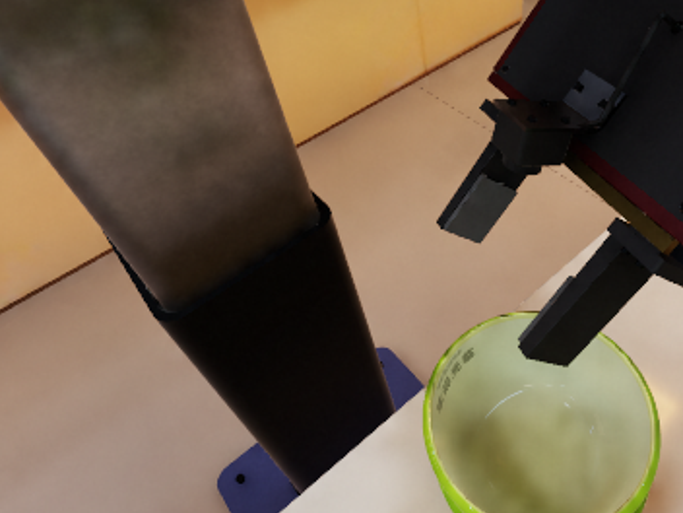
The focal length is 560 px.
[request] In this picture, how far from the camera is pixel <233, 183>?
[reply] 0.43 m
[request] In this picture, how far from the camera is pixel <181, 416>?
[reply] 1.34 m
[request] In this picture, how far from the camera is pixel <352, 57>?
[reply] 1.72 m
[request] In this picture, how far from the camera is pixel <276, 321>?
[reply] 0.54 m
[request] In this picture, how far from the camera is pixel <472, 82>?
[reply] 1.87 m
